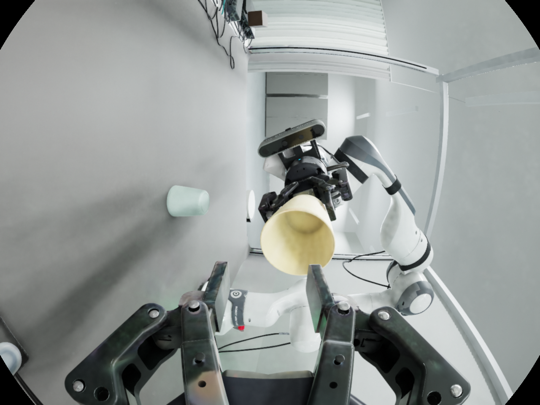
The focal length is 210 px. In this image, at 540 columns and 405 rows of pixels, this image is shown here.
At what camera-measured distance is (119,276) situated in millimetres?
293

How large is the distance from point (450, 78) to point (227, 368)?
5.559 feet

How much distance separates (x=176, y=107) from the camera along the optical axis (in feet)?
1.44

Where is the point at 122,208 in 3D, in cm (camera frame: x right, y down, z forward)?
(-25.4, 1.1, 30.7)

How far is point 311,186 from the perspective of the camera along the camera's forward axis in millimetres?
304

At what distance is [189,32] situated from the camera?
1.356 ft

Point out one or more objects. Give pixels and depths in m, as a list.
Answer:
- brown box (253, 21): 0.770 m
- green cup (196, 202): 0.445 m
- yellow cup (309, 241): 0.266 m

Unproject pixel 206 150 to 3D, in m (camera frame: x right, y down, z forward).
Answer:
(-0.201, -0.164, 0.638)

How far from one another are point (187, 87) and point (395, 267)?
790 millimetres

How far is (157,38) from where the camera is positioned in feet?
1.01

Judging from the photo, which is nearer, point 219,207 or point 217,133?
point 217,133

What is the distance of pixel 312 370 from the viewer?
0.57 metres

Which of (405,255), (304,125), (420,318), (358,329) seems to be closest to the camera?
(358,329)

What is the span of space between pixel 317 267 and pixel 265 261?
3.868 feet

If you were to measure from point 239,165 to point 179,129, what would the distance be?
56.3 centimetres

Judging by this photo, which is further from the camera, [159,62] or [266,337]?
[266,337]

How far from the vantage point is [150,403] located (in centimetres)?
28.7

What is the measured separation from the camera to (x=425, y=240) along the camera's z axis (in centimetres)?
45.5
